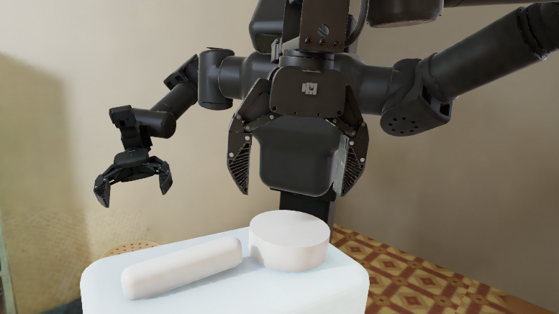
[request] What depth does the camera see the spot at pixel (103, 177) at?
[reply] 27.9 inches.
[request] What depth does the camera see the spot at pixel (370, 72) at?
[reply] 25.8 inches.
[request] What depth does the camera see the spot at pixel (11, 302) at?
[reply] 42.6 inches.
[request] What depth does the camera see the spot at pixel (204, 247) at?
[reply] 13.1 inches.
[request] What depth does the camera see the spot at pixel (322, 266) at?
[reply] 14.6 inches.
[request] What depth does the camera see the spot at pixel (555, 49) at?
[reply] 18.2 inches.
[request] Calculate the distance from the spot at pixel (11, 302) to the spot at pixel (204, 247).
[reply] 46.8 inches.
